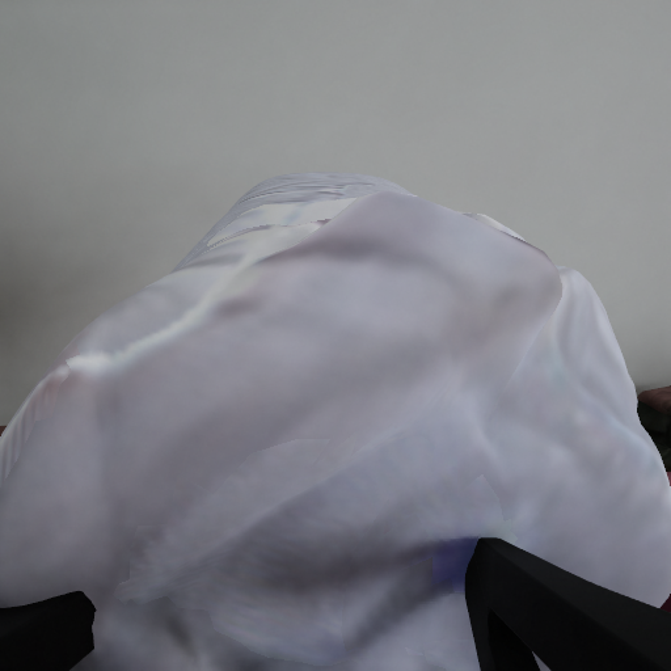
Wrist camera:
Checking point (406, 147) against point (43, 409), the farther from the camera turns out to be point (406, 147).
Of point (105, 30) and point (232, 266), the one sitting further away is point (105, 30).
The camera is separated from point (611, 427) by 9 centimetres.
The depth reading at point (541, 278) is 7 centimetres.
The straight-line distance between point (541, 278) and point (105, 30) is 64 centimetres.
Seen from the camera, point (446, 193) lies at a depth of 62 centimetres.
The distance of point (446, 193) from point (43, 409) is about 61 centimetres.
